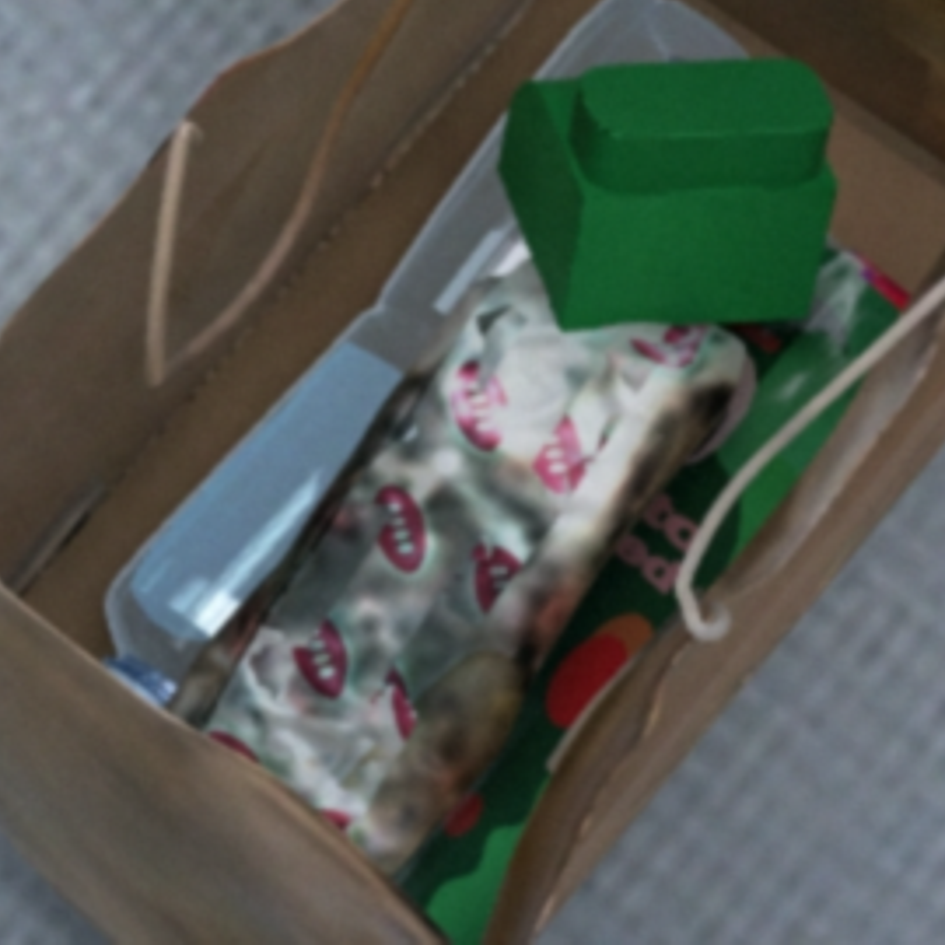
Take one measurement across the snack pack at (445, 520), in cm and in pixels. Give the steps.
Actual span ≈ 6.7 cm
Edge pixels: (351, 451), (573, 614)
Span in the image = √((573 - 351)² + (614 - 451)²) = 275 px
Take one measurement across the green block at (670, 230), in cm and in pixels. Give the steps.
Actual span ≈ 6.3 cm
Edge pixels: (661, 63), (676, 324)
Span in the image = √((676 - 661)² + (324 - 63)²) = 261 px
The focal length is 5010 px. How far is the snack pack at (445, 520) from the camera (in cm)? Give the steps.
Depth = focal length × actual span / span in the image = 5010 × 6.7 / 275 = 122.1 cm
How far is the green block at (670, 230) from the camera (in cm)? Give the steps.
Depth = focal length × actual span / span in the image = 5010 × 6.3 / 261 = 120.9 cm
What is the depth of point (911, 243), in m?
1.288
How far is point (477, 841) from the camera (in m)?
1.175
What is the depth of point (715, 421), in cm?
118.4
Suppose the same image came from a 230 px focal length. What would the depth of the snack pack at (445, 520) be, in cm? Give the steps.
Depth = focal length × actual span / span in the image = 230 × 6.7 / 275 = 5.6 cm
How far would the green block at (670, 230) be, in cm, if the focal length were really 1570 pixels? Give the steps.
Depth = focal length × actual span / span in the image = 1570 × 6.3 / 261 = 37.9 cm
